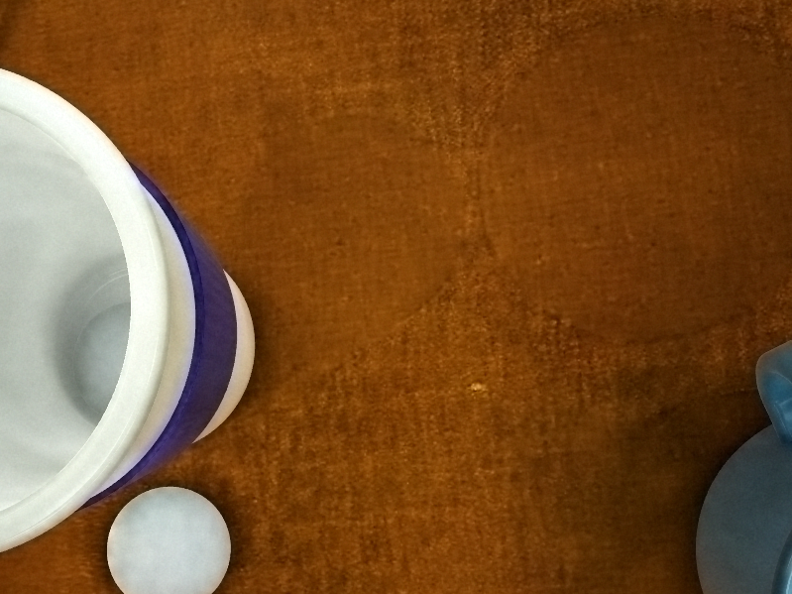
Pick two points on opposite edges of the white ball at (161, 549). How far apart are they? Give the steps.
True span ≈ 3.6 cm
Edge pixels: (107, 549), (230, 549)
Span in pixels = 230 - 107 = 123 px
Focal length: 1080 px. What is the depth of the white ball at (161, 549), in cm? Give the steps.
Distance from the camera = focal length × true span / span in pixels = 1080 × 3.6 / 123 = 31.6 cm
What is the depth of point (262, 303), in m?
0.347
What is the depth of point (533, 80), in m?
0.336
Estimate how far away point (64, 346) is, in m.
0.344
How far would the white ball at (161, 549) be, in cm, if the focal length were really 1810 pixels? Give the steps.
Distance from the camera = focal length × true span / span in pixels = 1810 × 3.6 / 123 = 53.0 cm
